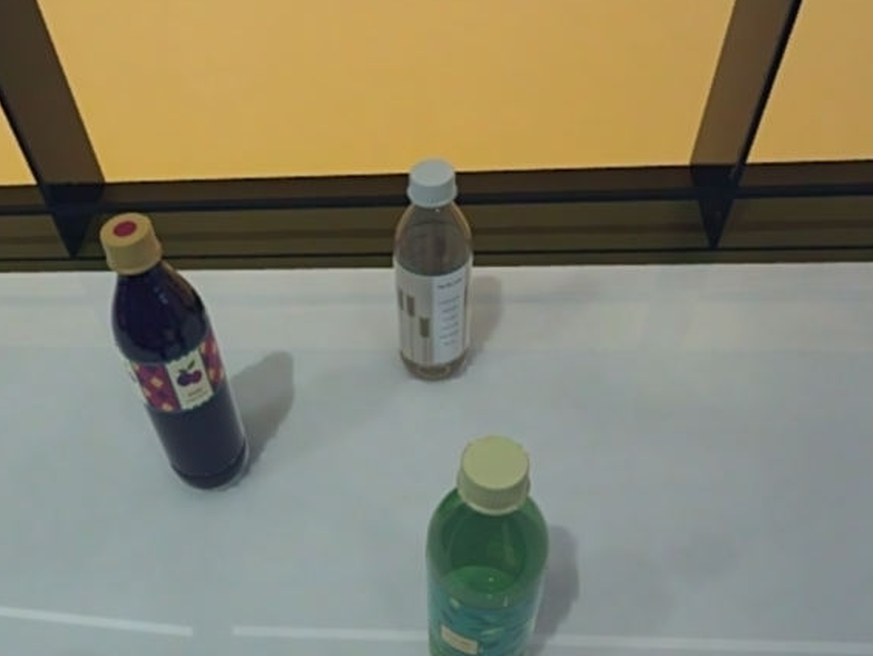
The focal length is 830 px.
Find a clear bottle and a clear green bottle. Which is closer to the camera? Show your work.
Clear bottle: at (434, 261), depth ≈ 57.4 cm
Clear green bottle: at (477, 548), depth ≈ 39.0 cm
Comparison: 39.0 < 57.4
Closer: clear green bottle
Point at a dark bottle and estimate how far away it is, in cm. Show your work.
Position in the image: (162, 323)
Edges: (137, 391), (223, 362)
Size in the image = √((223 − 137)² + (391 − 362)²) = 91 px
Real size ≈ 6.0 cm
Distance = focal length × real size / size in the image = 830 × 6.0 / 91 = 54.7 cm
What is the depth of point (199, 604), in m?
0.585
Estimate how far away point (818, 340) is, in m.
0.664
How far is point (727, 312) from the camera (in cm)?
69.2
